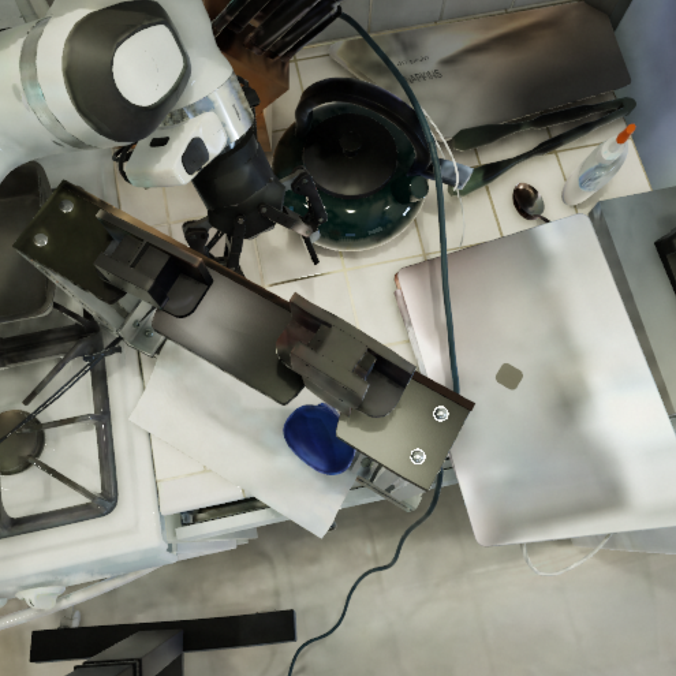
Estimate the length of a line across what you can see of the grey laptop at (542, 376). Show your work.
Physical span ≈ 35.5 cm
Edges: (498, 237), (594, 535)
Apparent span = sqrt((594 - 498)^2 + (535 - 237)^2) = 313 px
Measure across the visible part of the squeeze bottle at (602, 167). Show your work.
Physical span ≈ 4.2 cm
Edges: (589, 154), (613, 177)
Apparent span = sqrt((613 - 589)^2 + (177 - 154)^2) = 33 px
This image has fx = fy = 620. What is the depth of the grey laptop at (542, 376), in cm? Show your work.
Distance = focal length * physical span / apparent span = 620 * 35.5 / 313 = 70.3 cm
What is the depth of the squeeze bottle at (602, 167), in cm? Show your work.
Distance = focal length * physical span / apparent span = 620 * 4.2 / 33 = 78.9 cm
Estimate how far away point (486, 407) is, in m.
0.734
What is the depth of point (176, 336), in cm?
52.3
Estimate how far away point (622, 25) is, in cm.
91.6
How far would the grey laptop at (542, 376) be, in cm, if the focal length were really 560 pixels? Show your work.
Distance = focal length * physical span / apparent span = 560 * 35.5 / 313 = 63.5 cm
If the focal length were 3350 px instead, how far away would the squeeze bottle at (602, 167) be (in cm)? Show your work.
Distance = focal length * physical span / apparent span = 3350 * 4.2 / 33 = 426.4 cm
